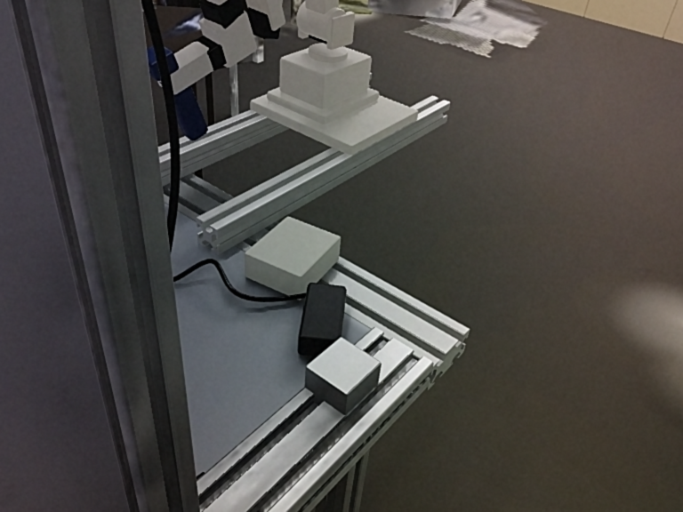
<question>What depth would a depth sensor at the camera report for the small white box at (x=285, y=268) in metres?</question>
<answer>0.540 m.</answer>
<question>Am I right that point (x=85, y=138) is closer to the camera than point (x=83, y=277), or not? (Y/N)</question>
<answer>Y.</answer>
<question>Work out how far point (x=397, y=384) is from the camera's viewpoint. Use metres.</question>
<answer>0.478 m.</answer>
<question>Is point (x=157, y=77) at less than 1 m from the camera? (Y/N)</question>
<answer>Y.</answer>
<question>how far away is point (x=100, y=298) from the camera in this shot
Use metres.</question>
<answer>0.224 m.</answer>
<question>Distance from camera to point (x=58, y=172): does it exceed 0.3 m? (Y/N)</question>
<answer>N.</answer>
